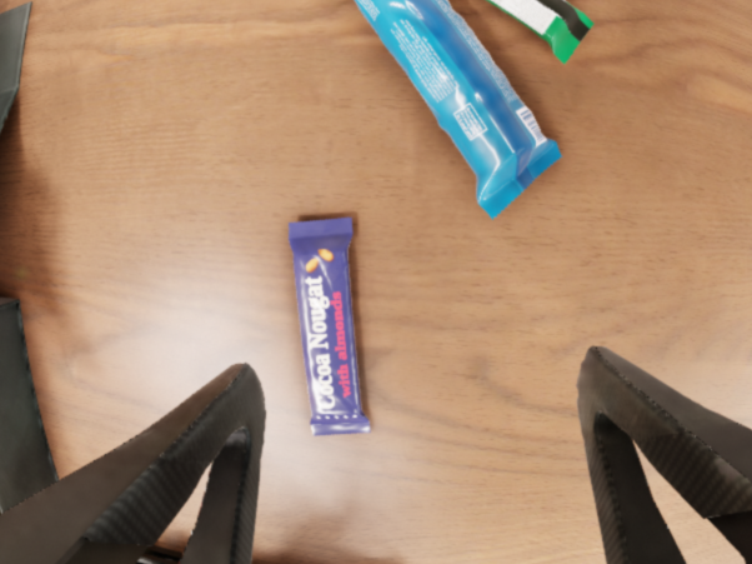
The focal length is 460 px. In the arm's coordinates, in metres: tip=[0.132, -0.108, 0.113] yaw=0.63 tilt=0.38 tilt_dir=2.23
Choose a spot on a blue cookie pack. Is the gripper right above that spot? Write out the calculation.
Blue cookie pack: pixel (477, 119)
Going straight down, the gripper lands at: (413, 263)
Gap right in the picture ≈ 0.034 m
Gap up in the picture ≈ 0.075 m
Picture right, in the arm's axes = (cos(yaw), sin(yaw)) = (cos(0.63), sin(0.63)) = (0.808, 0.589)
Picture up, in the arm's axes = (-sin(yaw), cos(yaw)) = (-0.589, 0.808)
Move = gap right × picture right + gap up × picture up = 0.034 × (0.808, 0.589) + 0.075 × (-0.589, 0.808) = (-0.017, 0.081) m
Goal = tip + move = (0.132, -0.108) + (-0.017, 0.081) = (0.115, -0.027) m
Distance to move = √((-0.017)² + 0.081²) = 0.083 m
Lined up (within 0.02 m)? 0.083 ≥ 0.02, so no
